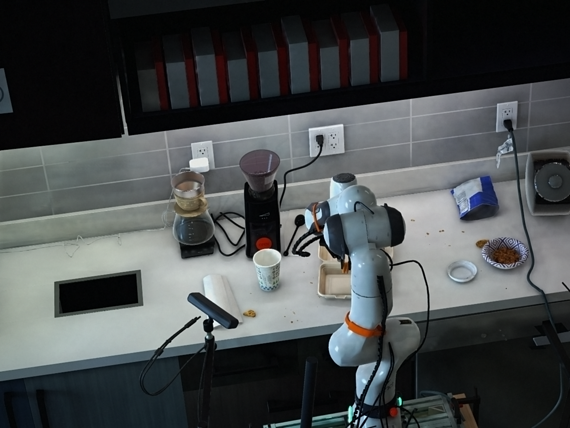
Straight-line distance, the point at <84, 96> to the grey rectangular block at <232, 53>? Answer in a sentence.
The distance is about 0.44 m.
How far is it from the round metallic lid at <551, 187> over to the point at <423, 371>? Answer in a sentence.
My estimate is 0.73 m.
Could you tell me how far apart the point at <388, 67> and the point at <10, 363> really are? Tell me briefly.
About 1.45 m, straight-line.
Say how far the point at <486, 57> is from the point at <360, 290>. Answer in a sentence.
They're about 0.95 m apart.
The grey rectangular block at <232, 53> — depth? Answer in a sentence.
The camera is 4.02 m from the grey rectangular block at <232, 53>.
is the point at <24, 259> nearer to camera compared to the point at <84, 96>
No
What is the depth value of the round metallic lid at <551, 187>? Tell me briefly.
Depth: 4.51 m.
